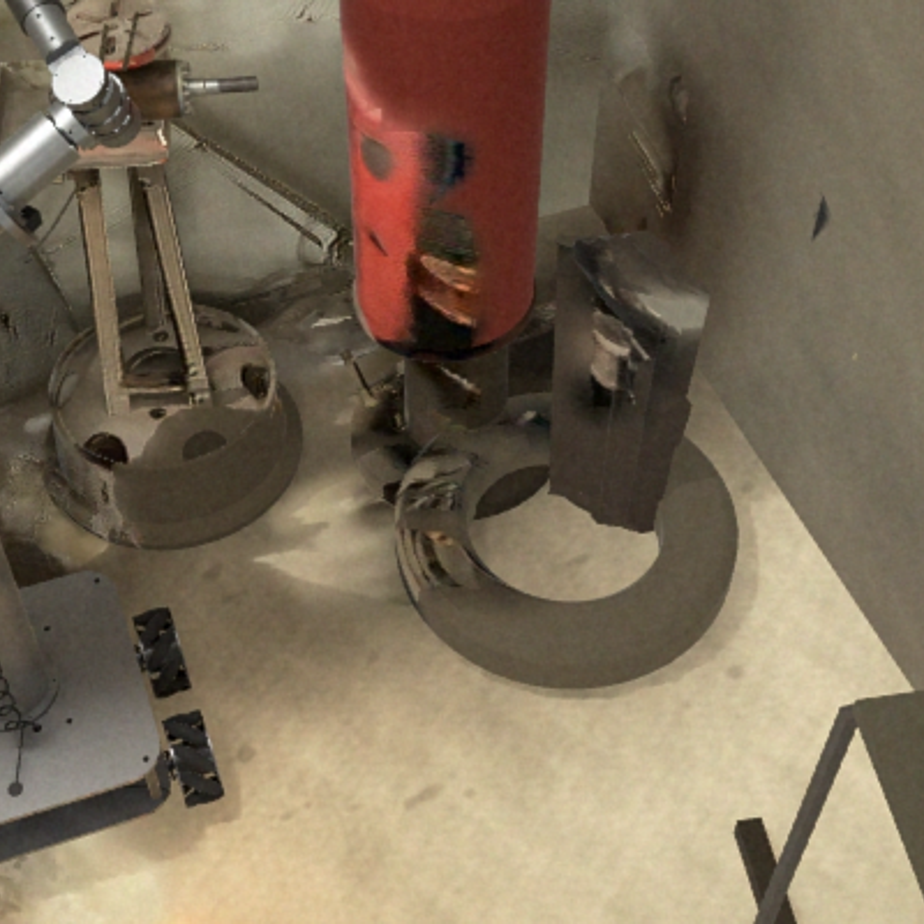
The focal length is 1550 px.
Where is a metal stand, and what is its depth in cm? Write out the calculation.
Location: (153, 259)
Edge pixels: (90, 292), (187, 274)
Size in pixels = sqrt((187 - 90)^2 + (292 - 274)^2) = 99 px
Real size: about 20.1 cm
Distance = focal length * real size / size in pixels = 1550 * 20.1 / 99 = 314.7 cm
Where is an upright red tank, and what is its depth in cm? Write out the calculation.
Location: (479, 197)
Edge pixels: (354, 252), (535, 252)
Size in pixels = 535 - 354 = 181 px
Real size: about 35.8 cm
Distance = focal length * real size / size in pixels = 1550 * 35.8 / 181 = 306.6 cm
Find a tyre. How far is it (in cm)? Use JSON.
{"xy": [495, 636], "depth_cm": 315.7}
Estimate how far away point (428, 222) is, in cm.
286.8
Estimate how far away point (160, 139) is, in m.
2.831
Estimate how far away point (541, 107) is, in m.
2.814
